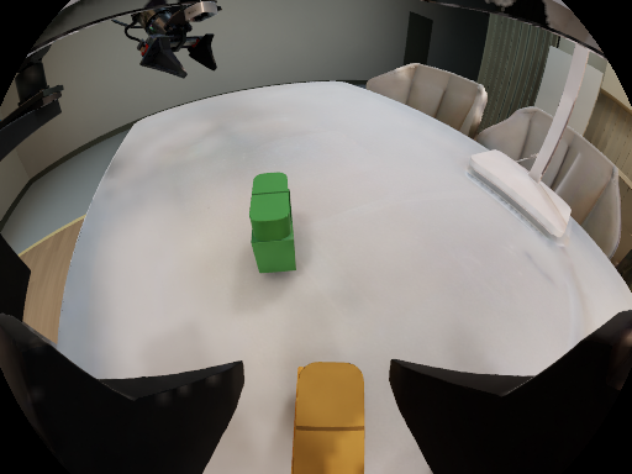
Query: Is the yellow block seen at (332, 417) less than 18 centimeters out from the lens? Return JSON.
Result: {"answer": true}
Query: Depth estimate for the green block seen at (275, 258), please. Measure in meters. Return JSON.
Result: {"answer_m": 0.177}
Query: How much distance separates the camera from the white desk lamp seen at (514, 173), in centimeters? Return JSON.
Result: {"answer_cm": 31.3}
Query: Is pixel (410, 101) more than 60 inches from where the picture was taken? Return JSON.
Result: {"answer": false}
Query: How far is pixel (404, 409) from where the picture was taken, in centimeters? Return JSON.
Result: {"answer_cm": 6.1}
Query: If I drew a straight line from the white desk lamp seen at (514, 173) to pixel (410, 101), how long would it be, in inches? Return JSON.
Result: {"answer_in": 26.0}
